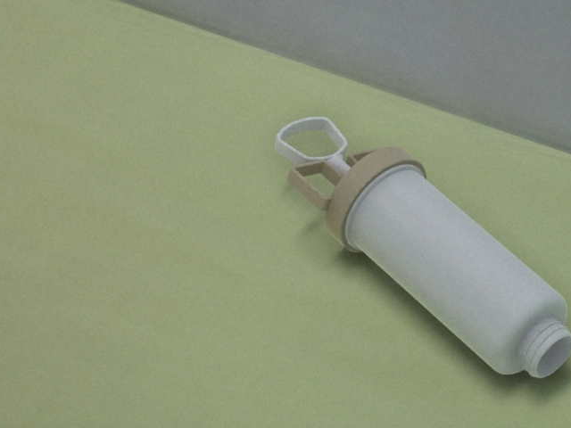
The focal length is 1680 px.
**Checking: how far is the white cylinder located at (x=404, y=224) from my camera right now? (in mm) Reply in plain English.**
Close to 727 mm.

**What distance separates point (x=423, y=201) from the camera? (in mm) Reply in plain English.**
The camera is 732 mm from point (x=423, y=201).

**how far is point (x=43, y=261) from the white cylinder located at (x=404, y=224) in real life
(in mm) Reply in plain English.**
176 mm

